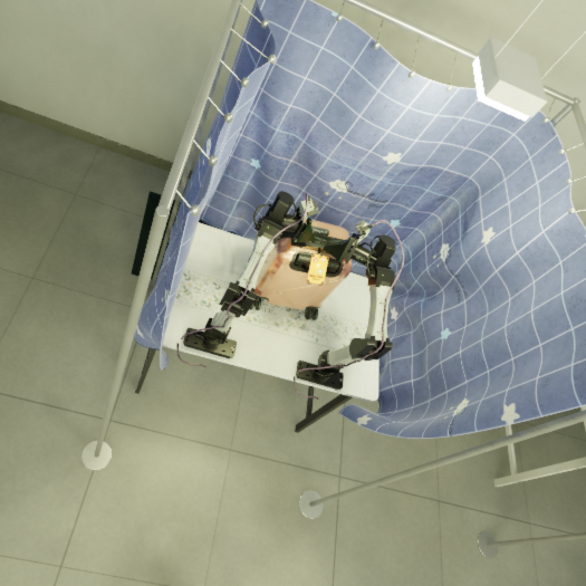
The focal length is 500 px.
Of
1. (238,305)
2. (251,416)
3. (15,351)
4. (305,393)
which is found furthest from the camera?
(305,393)

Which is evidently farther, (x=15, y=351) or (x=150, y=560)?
(x=15, y=351)

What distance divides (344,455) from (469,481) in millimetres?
791

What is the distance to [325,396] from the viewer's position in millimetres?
2848

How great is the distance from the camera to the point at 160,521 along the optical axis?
224.4cm

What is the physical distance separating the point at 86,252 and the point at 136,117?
85.4 centimetres

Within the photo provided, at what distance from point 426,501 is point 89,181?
8.700 ft

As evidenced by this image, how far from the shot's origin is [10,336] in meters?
2.358

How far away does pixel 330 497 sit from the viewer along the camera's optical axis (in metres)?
2.325

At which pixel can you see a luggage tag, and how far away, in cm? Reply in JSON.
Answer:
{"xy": [319, 258], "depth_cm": 178.6}

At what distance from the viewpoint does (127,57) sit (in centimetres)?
253.2

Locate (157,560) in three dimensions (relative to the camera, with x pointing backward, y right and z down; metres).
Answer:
(-2.174, -0.581, 1.145)

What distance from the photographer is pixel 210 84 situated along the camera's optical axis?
0.963 meters

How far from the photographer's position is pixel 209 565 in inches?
88.23

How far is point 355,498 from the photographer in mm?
2638

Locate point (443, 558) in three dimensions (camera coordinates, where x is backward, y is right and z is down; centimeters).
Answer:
(-266.8, 77.3, 136.5)

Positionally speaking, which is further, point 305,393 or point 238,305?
point 305,393

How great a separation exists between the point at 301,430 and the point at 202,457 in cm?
52.8
